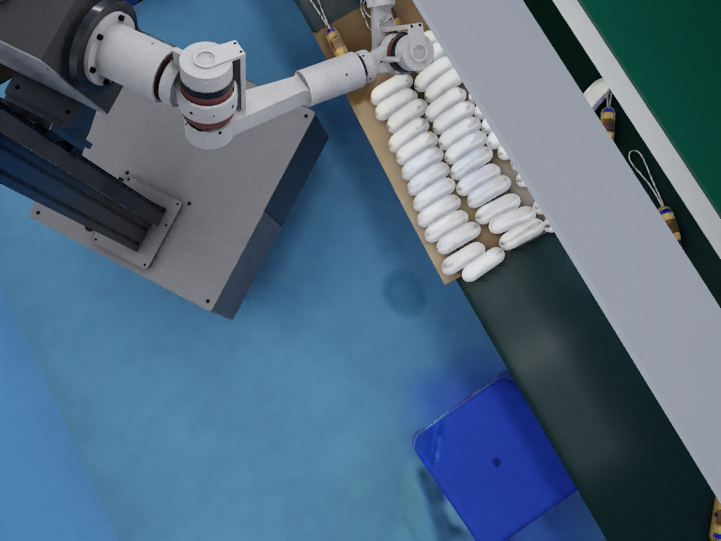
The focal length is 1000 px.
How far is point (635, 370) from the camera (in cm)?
193.3
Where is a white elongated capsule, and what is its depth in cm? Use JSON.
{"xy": [416, 167], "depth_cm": 202.5}
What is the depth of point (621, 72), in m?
1.461
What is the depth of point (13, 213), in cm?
298.8
